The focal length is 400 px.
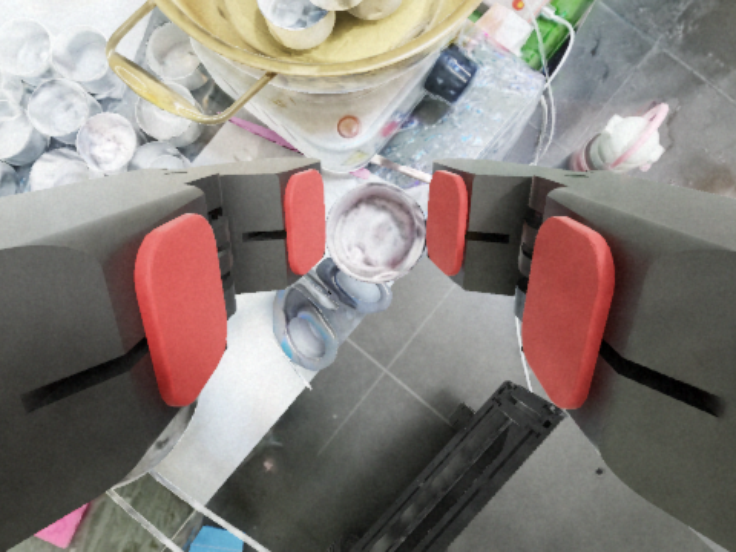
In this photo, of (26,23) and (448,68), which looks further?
(26,23)

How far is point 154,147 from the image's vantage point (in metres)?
0.286

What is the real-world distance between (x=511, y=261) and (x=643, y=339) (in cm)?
6.9

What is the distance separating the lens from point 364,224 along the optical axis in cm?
18.1

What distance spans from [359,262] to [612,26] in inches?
38.65

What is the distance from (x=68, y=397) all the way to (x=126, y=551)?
0.311 metres

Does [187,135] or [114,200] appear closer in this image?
[114,200]

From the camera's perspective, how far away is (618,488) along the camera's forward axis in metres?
0.391

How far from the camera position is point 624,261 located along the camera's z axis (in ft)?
0.196

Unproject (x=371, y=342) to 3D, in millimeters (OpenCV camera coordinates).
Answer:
(7, 133, 804)

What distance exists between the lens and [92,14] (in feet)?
1.000

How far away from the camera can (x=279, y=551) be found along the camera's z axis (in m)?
0.782

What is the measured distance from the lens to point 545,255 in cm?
8.1

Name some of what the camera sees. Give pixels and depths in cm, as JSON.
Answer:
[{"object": "small round cup", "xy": [368, 235], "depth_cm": 18.0}, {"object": "gold pot", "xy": [385, 42], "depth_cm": 23.5}, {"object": "scissors", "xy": [293, 296], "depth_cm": 28.2}]

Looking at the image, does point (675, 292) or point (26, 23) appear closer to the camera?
point (675, 292)

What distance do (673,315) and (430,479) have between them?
55.2cm

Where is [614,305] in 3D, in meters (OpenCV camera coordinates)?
(0.038, 0.005, 0.062)

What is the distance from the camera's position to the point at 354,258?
7.10 inches
